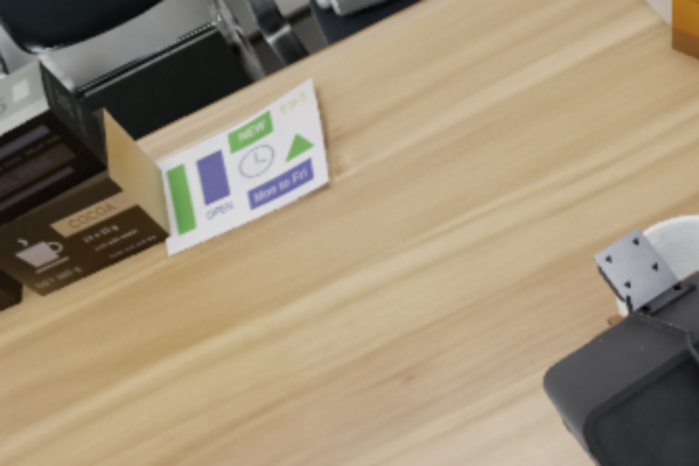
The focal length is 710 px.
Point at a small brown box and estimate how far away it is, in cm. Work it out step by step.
Location: (50, 243)
Edge pixels: (18, 279), (149, 157)
Span in pixels = √((149 − 18)² + (279 − 157)²) = 179 px
Actual span ≈ 17.5 cm
Distance from the camera = focal length × actual span ÷ span in pixels = 710 × 17.5 ÷ 179 = 69.4 cm
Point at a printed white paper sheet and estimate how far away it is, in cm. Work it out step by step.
Location: (222, 166)
Edge pixels: (168, 214), (321, 129)
Span in pixels = √((321 − 168)² + (214 − 129)²) = 175 px
Actual span ≈ 18.1 cm
Distance from the camera = focal length × actual span ÷ span in pixels = 710 × 18.1 ÷ 175 = 73.4 cm
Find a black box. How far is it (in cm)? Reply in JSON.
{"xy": [7, 133], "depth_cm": 58.3}
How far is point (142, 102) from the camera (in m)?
1.550
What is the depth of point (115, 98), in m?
1.583
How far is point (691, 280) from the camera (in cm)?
35.0
